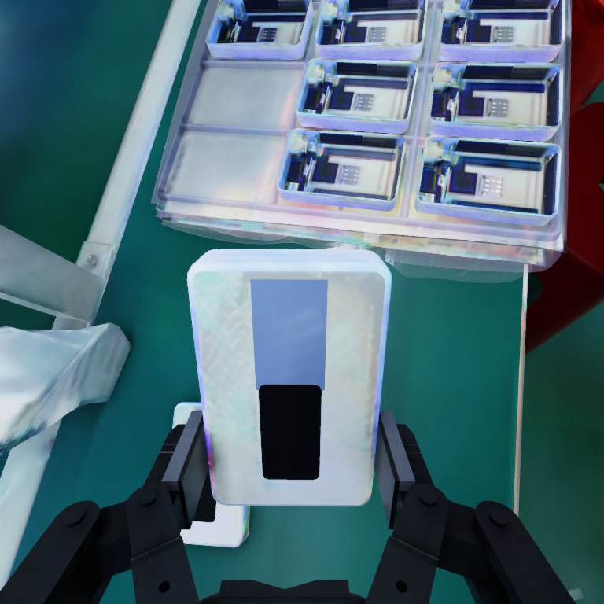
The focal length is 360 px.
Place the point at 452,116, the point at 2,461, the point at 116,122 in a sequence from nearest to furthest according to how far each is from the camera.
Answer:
the point at 452,116, the point at 2,461, the point at 116,122

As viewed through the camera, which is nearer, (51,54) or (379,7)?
(379,7)

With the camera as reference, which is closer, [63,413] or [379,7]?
[63,413]

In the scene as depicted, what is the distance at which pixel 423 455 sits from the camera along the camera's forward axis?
0.291m

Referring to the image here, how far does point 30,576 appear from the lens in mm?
88

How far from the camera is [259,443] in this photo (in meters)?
0.141

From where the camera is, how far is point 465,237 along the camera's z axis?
0.308 meters

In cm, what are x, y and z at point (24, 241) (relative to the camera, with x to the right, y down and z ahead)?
(-22.4, -4.9, 29.3)

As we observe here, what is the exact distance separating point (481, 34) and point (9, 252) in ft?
1.537

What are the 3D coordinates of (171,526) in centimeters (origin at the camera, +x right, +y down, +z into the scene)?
(-3.6, 6.2, 10.0)

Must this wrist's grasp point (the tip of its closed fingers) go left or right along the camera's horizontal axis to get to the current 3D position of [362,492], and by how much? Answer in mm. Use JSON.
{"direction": "right", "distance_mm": 29}

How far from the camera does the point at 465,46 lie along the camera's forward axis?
339 millimetres

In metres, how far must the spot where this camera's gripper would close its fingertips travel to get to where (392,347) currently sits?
0.185

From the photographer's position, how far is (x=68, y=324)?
37.1cm

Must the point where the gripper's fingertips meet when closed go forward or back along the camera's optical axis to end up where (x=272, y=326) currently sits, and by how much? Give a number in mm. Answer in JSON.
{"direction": "back", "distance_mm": 31}

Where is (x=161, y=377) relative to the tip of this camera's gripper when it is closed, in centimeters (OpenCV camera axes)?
(-12.8, 1.8, 19.0)

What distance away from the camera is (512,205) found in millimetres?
306

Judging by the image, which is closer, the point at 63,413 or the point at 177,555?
the point at 177,555

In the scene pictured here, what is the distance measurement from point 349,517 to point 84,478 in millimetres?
238

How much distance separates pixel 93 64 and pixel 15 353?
0.431 metres

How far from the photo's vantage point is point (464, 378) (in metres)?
0.302

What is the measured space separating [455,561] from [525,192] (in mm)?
301

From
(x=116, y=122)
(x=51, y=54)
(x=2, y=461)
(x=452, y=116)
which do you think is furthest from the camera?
(x=51, y=54)

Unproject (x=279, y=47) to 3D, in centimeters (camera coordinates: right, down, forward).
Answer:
(-2.3, -26.4, 37.8)

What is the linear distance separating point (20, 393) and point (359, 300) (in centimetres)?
27.9

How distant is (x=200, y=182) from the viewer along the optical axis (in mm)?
366

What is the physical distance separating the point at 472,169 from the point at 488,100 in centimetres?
7.5
